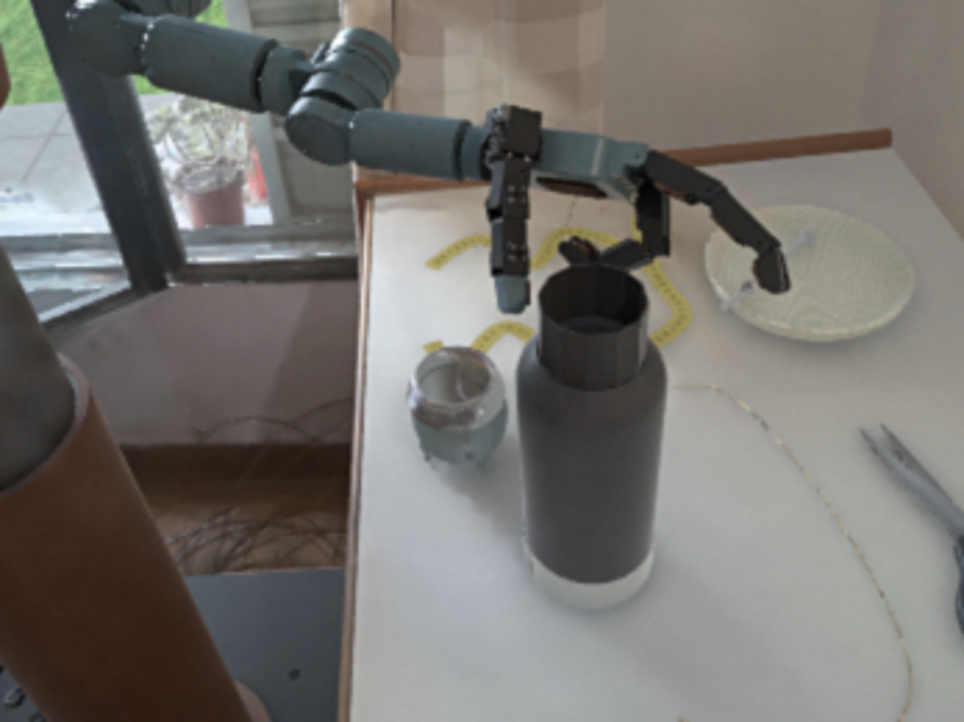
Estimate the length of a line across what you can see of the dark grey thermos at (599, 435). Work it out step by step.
Real size ≈ 8.8 cm
Opposite edges: (520, 435), (663, 435)
Size in the image = 663 - 520 = 143 px
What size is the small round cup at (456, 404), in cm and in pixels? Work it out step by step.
Real size ≈ 9.3 cm
Opposite edges: (456, 347), (456, 463)
Size in the image = 463 - 347 = 116 px
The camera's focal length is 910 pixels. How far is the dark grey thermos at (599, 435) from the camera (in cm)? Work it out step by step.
Distance = focal length × real size / size in the image = 910 × 8.8 / 143 = 56.0 cm
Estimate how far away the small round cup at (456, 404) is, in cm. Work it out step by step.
Distance = focal length × real size / size in the image = 910 × 9.3 / 116 = 73.0 cm
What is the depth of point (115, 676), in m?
0.75
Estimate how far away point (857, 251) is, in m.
0.91
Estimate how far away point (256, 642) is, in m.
1.12
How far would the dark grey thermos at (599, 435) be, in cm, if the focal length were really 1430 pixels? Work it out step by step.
Distance = focal length × real size / size in the image = 1430 × 8.8 / 143 = 88.0 cm
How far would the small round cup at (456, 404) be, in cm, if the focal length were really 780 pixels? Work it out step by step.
Distance = focal length × real size / size in the image = 780 × 9.3 / 116 = 62.5 cm
